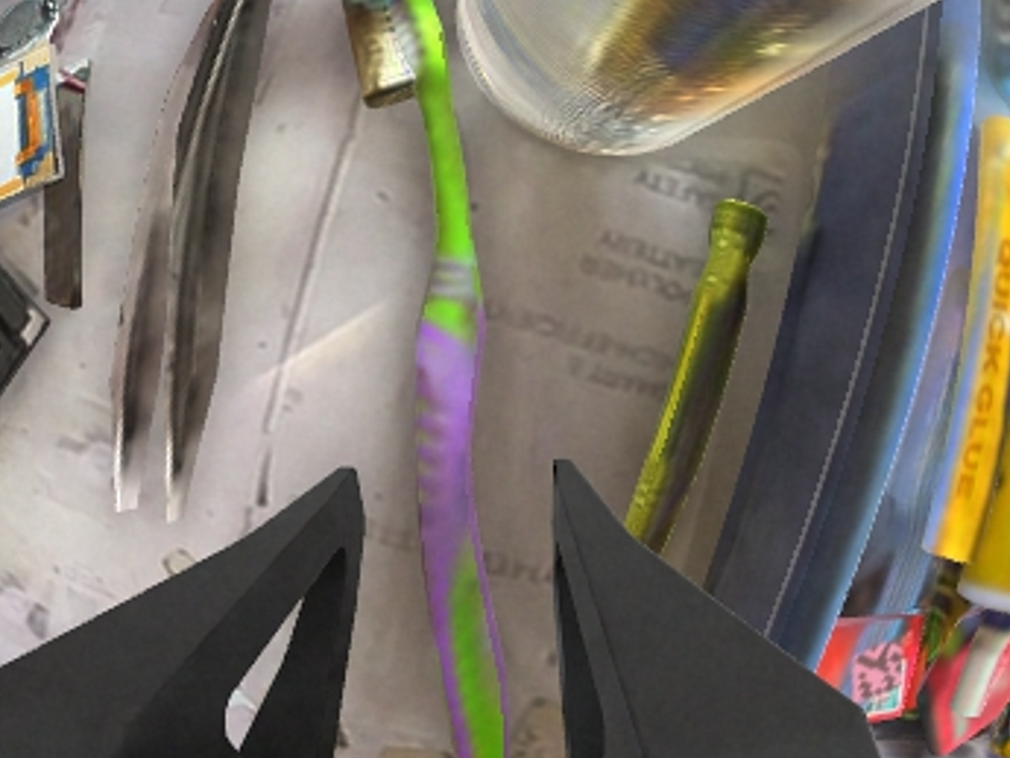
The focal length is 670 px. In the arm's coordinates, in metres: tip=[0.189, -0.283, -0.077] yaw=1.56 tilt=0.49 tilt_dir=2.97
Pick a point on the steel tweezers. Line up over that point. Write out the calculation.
Steel tweezers: pixel (197, 212)
Where the gripper would land: (455, 472)
Gap right in the picture ≈ -0.057 m
Gap up in the picture ≈ 0.055 m
Picture right, in the arm's axes = (cos(yaw), sin(yaw)) = (cos(1.56), sin(1.56)) = (0.011, 1.000)
Picture up, in the arm's axes = (-sin(yaw), cos(yaw)) = (-1.000, 0.011)
Move = gap right × picture right + gap up × picture up = -0.057 × (0.011, 1.000) + 0.055 × (-1.000, 0.011) = (-0.056, -0.056) m
New position = tip + move = (0.189, -0.283) + (-0.056, -0.056) = (0.133, -0.339) m
Length of the move = √((-0.056)² + (-0.056)²) = 0.079 m
Lined up to begin with (within 0.02 m)? 0.079 ≥ 0.02, so no
